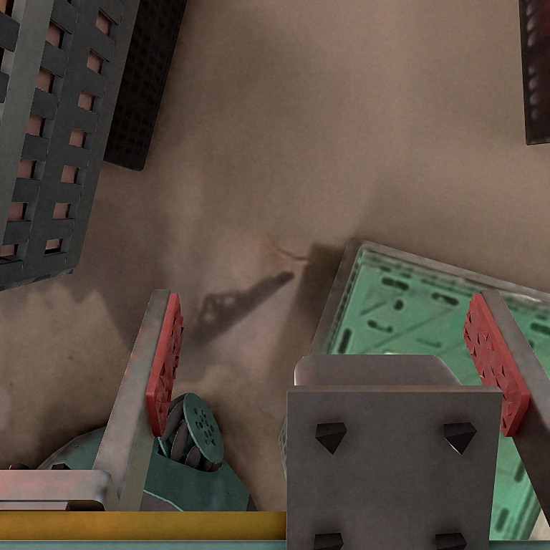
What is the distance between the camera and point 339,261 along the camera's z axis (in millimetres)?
1010

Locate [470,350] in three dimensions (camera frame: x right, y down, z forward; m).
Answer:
(0.059, 0.023, 0.164)

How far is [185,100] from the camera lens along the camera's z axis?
0.99 meters

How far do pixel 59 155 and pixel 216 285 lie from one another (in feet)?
2.23

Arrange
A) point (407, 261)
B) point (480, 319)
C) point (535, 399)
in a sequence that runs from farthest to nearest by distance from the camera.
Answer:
1. point (407, 261)
2. point (480, 319)
3. point (535, 399)

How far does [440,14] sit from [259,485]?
935 mm

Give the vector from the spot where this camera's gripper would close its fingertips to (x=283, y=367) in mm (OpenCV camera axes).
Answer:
(2, 164, 874)

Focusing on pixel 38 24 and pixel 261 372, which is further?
pixel 261 372

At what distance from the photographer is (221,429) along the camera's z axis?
1064 millimetres

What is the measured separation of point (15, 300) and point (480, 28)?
99.4 centimetres

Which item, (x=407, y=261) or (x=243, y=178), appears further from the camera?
(x=243, y=178)

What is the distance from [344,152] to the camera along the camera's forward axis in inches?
38.81

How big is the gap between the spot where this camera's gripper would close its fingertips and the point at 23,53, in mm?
230

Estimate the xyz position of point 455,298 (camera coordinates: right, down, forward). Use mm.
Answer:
(271, 35, 818)

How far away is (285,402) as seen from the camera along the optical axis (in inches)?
41.31

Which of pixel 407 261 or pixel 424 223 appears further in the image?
pixel 424 223

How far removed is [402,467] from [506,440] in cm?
87.3

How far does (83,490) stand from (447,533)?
0.208ft

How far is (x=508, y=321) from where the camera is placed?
0.493 ft

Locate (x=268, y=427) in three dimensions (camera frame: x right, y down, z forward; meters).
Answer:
(-0.013, 0.296, 1.057)

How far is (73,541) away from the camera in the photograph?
8.9cm

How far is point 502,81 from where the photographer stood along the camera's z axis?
0.95m

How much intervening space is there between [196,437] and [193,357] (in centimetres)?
17.7

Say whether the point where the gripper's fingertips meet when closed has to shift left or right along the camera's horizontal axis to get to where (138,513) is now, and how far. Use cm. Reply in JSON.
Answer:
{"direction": "left", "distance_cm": 3.9}

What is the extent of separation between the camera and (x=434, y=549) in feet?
0.24

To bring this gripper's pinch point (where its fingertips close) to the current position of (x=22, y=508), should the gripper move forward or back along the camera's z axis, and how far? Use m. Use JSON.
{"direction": "back", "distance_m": 0.070}

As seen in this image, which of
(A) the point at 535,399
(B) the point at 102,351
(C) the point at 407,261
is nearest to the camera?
(A) the point at 535,399
